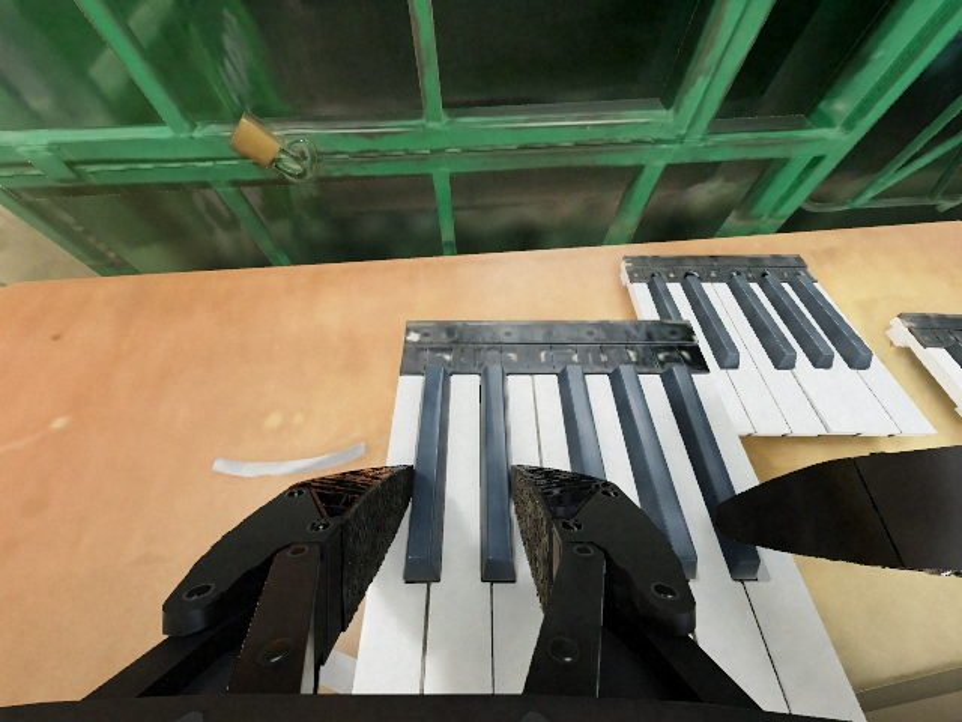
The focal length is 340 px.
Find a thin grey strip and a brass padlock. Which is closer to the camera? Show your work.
Thin grey strip: at (233, 468), depth ≈ 25.0 cm
Brass padlock: at (257, 140), depth ≈ 30.0 cm
Compare the depths: 25.0 < 30.0
Answer: thin grey strip
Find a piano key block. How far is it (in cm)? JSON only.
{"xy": [746, 328], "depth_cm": 27.4}
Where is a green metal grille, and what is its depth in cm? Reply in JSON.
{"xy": [731, 27], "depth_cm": 26.9}
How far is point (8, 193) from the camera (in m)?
0.344
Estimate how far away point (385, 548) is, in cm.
11.1
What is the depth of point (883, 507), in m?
0.087
